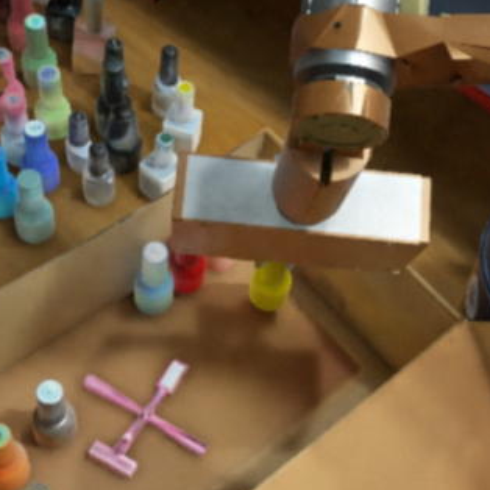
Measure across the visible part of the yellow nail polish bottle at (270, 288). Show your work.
Actual span ~ 3.1 cm
Endpoints: (249, 287), (288, 290)
Apparent span = sqrt((288 - 249)**2 + (290 - 287)**2) = 39 px
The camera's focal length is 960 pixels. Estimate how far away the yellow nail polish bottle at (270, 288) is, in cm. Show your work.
Distance from the camera = focal length * actual span / apparent span = 960 * 3.1 / 39 = 76.3 cm
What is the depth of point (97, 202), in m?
0.833
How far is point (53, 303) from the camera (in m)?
0.713
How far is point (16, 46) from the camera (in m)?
0.916
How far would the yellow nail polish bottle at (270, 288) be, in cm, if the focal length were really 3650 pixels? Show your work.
Distance from the camera = focal length * actual span / apparent span = 3650 * 3.1 / 39 = 290.1 cm
